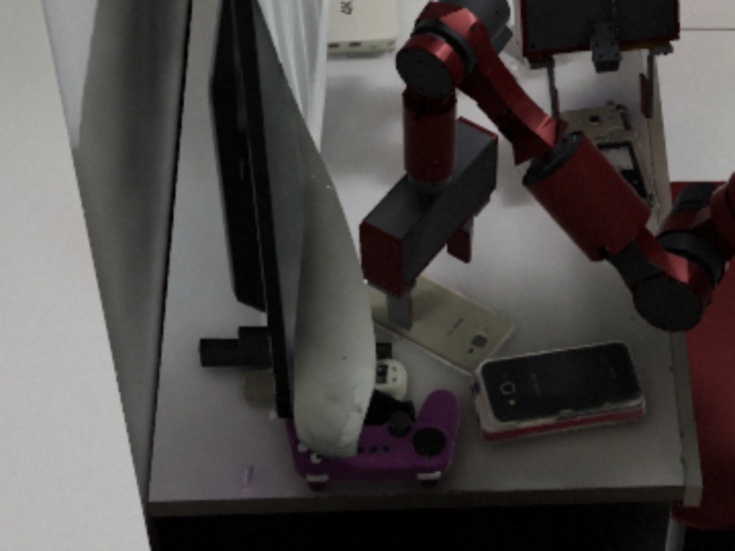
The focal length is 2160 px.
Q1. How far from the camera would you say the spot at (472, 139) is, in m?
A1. 1.96

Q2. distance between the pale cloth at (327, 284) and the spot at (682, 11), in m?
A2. 1.85

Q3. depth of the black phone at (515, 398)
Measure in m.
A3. 1.97

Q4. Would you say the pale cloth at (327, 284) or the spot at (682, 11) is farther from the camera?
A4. spot at (682, 11)

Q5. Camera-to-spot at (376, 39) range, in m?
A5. 2.30

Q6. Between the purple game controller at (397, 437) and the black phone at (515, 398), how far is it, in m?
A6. 0.12

